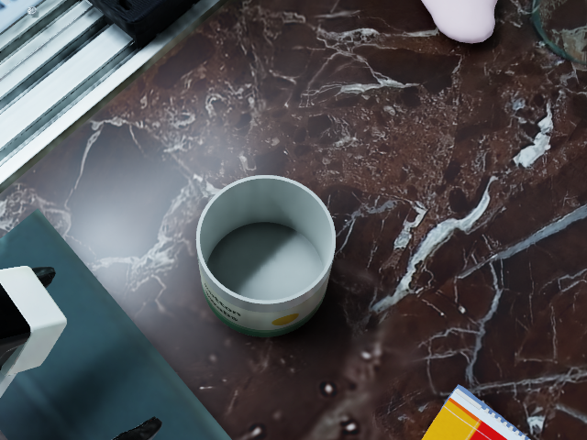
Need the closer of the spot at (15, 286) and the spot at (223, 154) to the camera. the spot at (15, 286)
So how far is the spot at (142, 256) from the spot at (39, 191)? 0.081 m
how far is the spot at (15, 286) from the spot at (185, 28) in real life 0.333 m
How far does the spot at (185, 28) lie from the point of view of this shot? 0.620 m
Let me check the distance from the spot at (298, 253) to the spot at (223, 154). 0.086 m
